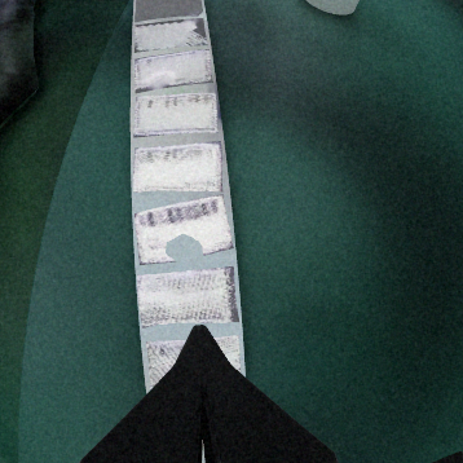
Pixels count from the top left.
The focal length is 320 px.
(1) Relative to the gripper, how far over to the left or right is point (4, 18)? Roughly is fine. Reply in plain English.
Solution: The sideways correction needed to align the end effector with point (4, 18) is 0.19 metres to the left.
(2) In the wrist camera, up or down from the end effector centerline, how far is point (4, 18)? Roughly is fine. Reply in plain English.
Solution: In the wrist view, the vertical jog that puts the tool tip in line with point (4, 18) is 0.19 metres up.
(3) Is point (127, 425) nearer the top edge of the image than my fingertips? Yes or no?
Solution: No.
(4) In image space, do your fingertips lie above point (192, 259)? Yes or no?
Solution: No.
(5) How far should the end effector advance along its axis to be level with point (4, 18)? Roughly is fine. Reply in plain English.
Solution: Along where the gripper points, the separation between its tips and point (4, 18) is 0.21 metres.
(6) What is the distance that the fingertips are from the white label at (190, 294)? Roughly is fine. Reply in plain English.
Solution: Right now, the white label at (190, 294) is 0.07 metres from the gripper tips.
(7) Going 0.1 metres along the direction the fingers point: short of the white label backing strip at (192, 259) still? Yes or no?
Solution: no
